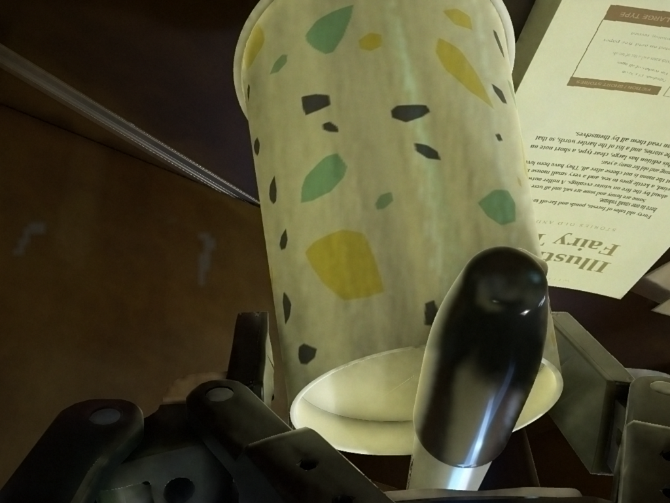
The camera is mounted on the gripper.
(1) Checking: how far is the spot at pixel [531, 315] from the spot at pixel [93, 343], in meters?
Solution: 0.214 meters
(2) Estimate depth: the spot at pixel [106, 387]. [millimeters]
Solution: 253 millimeters
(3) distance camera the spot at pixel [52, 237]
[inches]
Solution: 10.8 inches
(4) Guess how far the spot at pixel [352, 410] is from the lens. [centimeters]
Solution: 16.5 centimeters
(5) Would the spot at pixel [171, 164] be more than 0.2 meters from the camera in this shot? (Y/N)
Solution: Y
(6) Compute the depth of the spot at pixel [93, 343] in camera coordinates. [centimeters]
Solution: 26.0 centimeters
